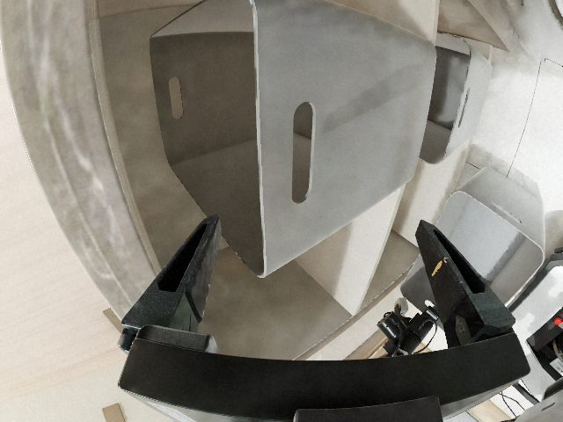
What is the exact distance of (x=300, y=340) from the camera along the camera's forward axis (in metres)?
0.598

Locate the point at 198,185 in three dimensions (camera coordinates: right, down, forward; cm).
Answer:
(-13.3, -4.1, 40.3)

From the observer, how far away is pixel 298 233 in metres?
0.232

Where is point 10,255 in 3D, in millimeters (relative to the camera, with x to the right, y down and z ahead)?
(-708, 116, 411)

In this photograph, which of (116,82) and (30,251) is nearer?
(116,82)

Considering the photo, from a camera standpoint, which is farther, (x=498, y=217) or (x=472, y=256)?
(x=472, y=256)

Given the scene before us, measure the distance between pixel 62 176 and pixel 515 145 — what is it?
858mm

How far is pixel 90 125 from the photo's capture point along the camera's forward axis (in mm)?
81

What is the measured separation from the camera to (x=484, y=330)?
64 millimetres

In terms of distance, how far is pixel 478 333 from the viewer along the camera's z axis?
65 mm

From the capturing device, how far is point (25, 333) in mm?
500

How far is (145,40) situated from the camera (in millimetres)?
410

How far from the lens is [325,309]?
2.207 feet

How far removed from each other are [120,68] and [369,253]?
0.656 meters

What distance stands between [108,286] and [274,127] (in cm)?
13.9

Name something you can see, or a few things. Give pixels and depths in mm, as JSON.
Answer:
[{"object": "gray bin", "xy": [308, 76], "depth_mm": 158}]

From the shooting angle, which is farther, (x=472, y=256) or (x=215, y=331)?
(x=472, y=256)

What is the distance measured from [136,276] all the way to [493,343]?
16.2 centimetres
